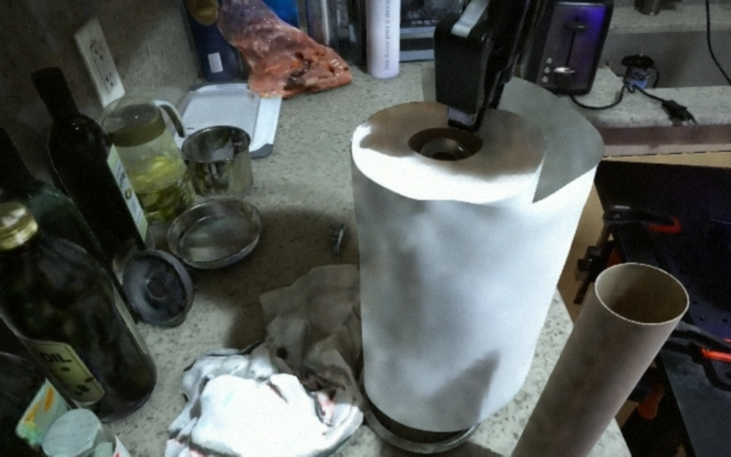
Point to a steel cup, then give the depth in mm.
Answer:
[234, 176], 749 mm

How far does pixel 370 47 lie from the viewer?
105.2cm

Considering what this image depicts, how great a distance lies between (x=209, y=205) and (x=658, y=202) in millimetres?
698

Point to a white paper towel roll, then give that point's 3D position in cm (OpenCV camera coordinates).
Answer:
(486, 269), at (7.5, 2.5, 30.0)

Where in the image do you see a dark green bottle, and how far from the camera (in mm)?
[70, 306], 393 mm

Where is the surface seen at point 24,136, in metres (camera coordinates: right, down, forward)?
(-0.369, -0.100, 0.522)

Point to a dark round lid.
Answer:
(169,279)

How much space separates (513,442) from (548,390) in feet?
0.587

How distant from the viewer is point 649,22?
131.5 centimetres

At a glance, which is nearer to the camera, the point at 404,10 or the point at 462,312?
the point at 462,312

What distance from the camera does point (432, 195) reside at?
27.9cm

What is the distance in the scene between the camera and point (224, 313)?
0.604 metres

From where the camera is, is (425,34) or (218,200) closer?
(218,200)

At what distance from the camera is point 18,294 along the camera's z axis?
14.73 inches

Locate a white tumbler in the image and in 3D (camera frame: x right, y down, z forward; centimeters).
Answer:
(387, 43), at (4.8, -39.6, 103.5)

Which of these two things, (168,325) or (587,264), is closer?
(168,325)

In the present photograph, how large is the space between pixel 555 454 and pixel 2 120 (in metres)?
0.594

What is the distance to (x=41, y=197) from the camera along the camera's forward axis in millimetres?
443

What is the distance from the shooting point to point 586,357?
0.917 ft

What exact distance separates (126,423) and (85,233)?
0.200 metres

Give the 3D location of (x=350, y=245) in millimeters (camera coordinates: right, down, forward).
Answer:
(-22, 24, 690)

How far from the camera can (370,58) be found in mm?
1069

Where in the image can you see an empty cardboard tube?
(601, 367)
